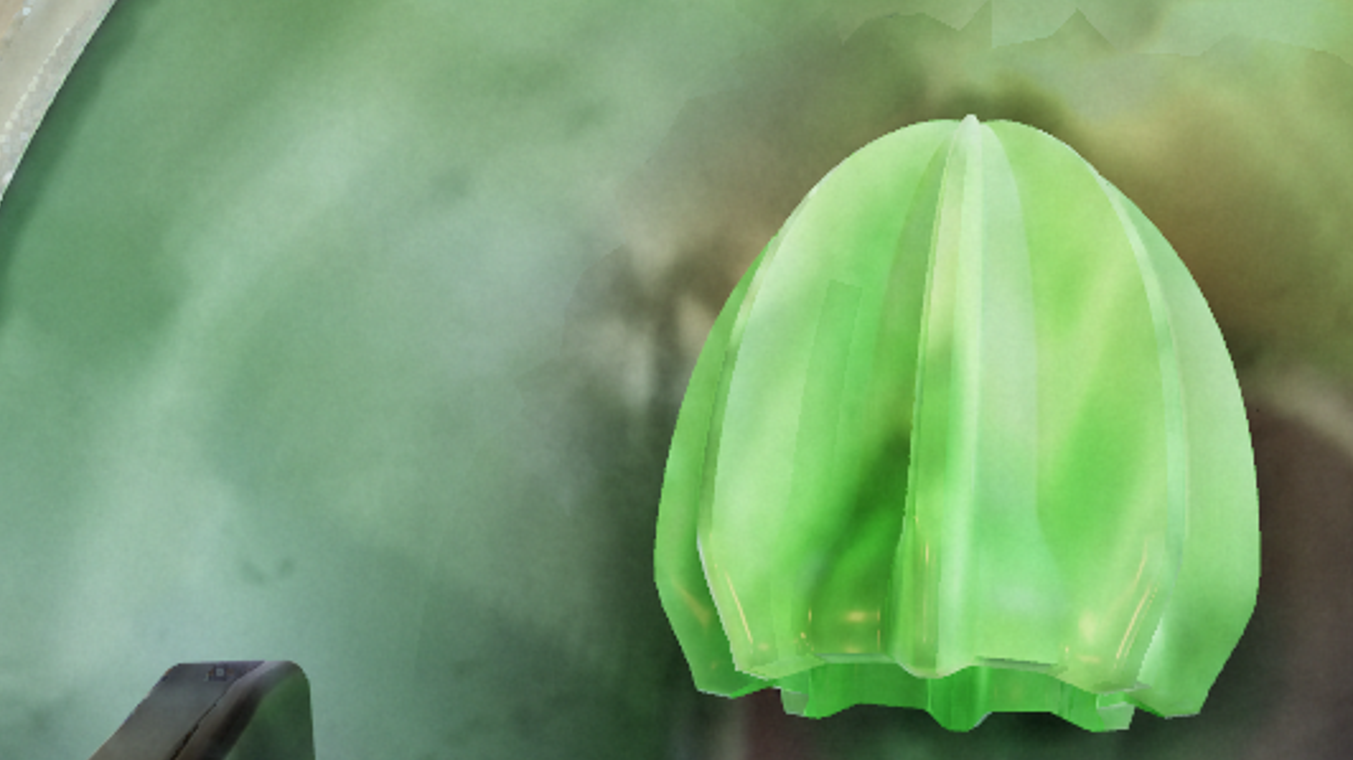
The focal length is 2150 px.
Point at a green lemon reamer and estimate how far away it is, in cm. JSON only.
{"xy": [982, 474], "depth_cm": 19.1}
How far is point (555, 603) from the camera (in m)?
0.233
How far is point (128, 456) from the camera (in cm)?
20.1
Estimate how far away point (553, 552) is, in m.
0.233
